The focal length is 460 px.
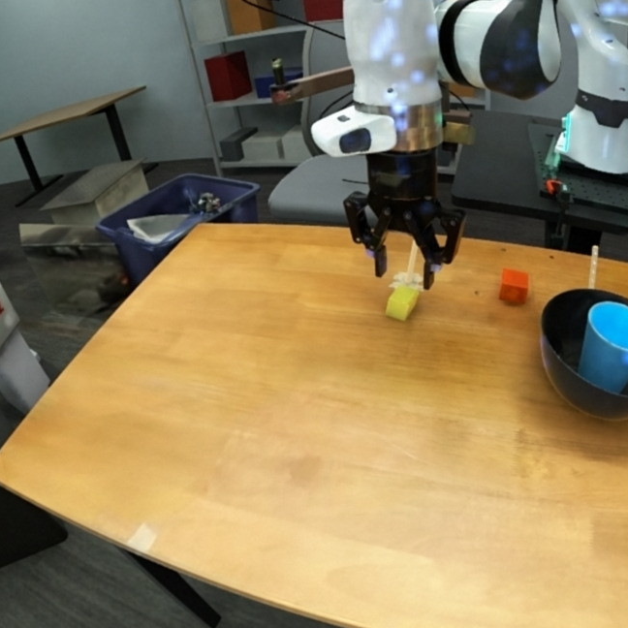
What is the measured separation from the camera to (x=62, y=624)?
88.3 cm

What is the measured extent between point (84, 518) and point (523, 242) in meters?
2.212

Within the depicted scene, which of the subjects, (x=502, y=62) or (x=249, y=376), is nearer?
(x=502, y=62)

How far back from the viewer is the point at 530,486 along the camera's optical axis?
0.370m

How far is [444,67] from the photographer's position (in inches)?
16.13

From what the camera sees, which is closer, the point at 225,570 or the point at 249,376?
the point at 225,570

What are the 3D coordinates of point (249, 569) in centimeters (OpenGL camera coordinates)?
(-5.0, -21.1, -33.7)

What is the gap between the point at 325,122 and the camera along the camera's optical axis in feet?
1.429

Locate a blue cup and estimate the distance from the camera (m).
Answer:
(612, 363), 0.390 m

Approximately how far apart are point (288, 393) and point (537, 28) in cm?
44.6

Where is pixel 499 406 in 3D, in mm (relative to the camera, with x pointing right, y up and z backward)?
(196, -92, -448)

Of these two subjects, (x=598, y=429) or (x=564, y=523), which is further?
(x=598, y=429)

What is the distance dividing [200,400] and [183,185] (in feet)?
5.522

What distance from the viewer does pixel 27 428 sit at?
1.585 feet

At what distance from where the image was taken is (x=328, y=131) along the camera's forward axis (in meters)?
0.414

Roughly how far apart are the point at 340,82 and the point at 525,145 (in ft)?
1.650

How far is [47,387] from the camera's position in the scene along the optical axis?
159.0 cm

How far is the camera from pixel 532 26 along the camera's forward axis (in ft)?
1.065
